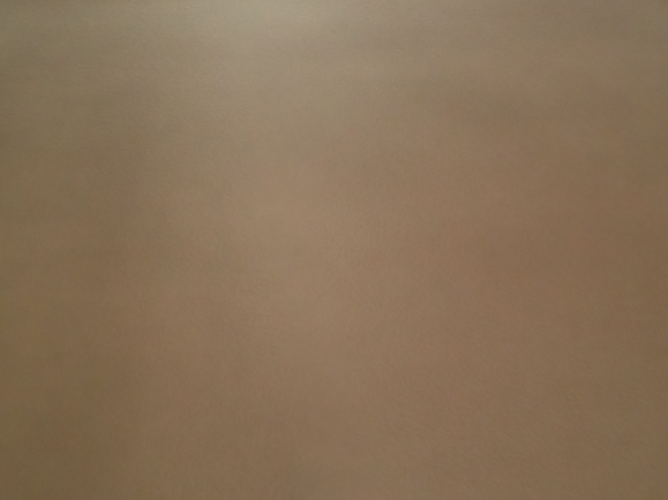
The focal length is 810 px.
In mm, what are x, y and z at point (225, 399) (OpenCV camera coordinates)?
(-41, 56, 306)

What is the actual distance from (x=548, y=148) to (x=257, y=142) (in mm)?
171

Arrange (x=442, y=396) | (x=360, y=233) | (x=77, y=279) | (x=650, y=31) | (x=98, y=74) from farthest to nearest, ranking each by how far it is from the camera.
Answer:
(x=650, y=31) > (x=98, y=74) > (x=360, y=233) > (x=77, y=279) > (x=442, y=396)

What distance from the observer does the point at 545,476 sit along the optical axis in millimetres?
275

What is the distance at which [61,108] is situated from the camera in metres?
0.517

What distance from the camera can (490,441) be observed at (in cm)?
28.8

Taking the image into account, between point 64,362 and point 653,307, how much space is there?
9.81 inches

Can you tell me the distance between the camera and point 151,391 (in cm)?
31.0

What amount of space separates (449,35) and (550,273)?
31.6 cm

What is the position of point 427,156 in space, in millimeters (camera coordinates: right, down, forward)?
(54, -54, 468)

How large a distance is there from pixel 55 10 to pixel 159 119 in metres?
0.233

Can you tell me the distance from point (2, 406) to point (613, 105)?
16.04 inches

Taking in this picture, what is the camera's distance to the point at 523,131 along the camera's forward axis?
494mm

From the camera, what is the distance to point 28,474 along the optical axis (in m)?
0.277

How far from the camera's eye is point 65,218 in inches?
16.19

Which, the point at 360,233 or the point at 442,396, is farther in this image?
the point at 360,233

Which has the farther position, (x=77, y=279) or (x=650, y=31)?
(x=650, y=31)

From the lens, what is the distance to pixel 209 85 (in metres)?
0.549

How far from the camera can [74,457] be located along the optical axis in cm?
28.3

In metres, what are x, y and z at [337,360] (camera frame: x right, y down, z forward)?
(0.001, 0.044, 0.324)

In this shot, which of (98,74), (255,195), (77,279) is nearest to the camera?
(77,279)

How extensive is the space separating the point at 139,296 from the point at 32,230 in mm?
81

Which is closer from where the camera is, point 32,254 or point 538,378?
point 538,378
